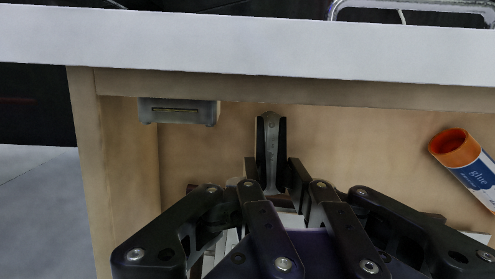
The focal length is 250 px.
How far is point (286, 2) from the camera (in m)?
0.806
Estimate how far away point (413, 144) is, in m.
0.206
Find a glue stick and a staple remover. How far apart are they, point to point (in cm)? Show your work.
Glue stick: pixel (457, 157), depth ≈ 18.2 cm
Staple remover: pixel (268, 153), depth ≈ 17.0 cm
Difference in the image plane ≈ 13.9 cm
Depth difference = 18.2 - 17.0 = 1.2 cm
Straight-line distance = √(difference in the image plane² + depth difference²) = √(13.9² + 1.2²) = 14.0 cm
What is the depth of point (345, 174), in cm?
21.4
